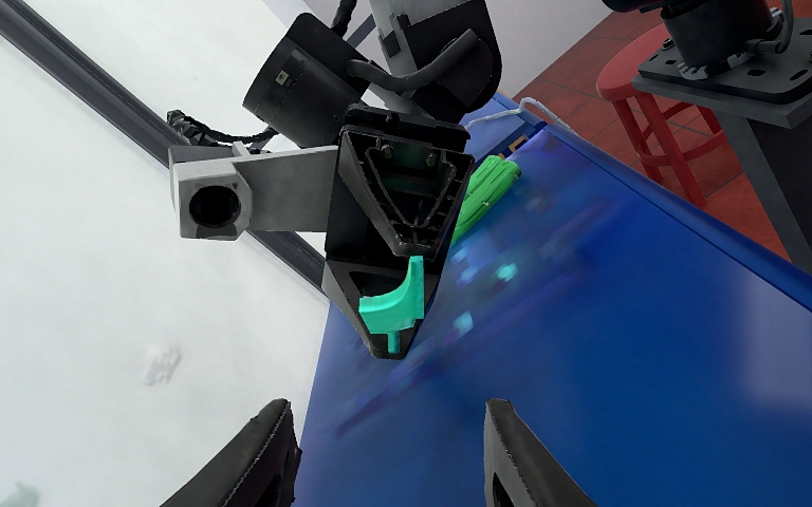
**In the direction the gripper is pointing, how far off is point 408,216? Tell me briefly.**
Around 14.6 cm to go.

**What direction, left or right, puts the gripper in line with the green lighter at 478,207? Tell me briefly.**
Confirmed: right.

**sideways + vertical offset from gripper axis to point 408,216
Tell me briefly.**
Shift 0.5 cm right and 1.2 cm down.

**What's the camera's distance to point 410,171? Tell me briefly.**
Somewhere near 20.5 cm.

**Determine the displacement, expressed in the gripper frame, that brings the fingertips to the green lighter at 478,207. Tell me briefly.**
Move 8.6 cm right, 10.4 cm down and 39.1 cm forward.

